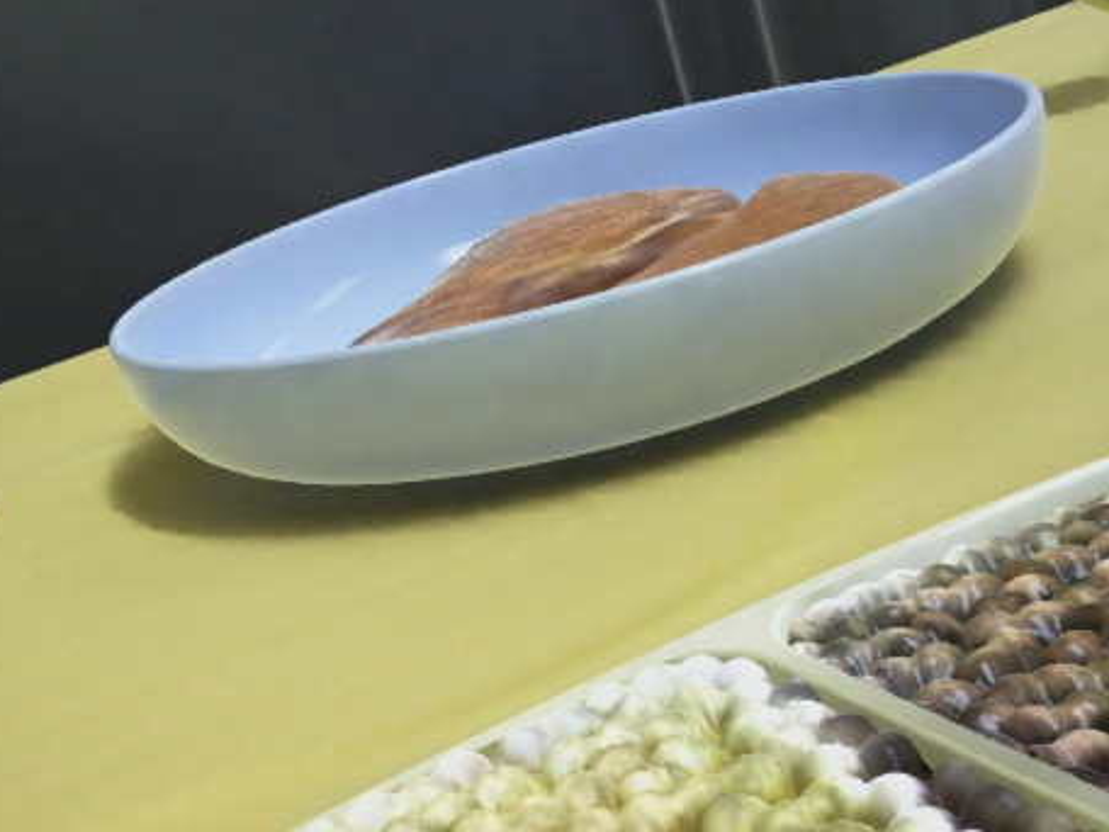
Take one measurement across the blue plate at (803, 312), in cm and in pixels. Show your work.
True span: about 18.0 cm
Edge pixels: (137, 403), (1042, 177)
Span in pixels = sqrt((1042 - 137)^2 + (403 - 177)^2) = 933 px
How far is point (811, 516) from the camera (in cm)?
27.7
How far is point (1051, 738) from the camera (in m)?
0.164
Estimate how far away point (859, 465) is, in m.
0.292
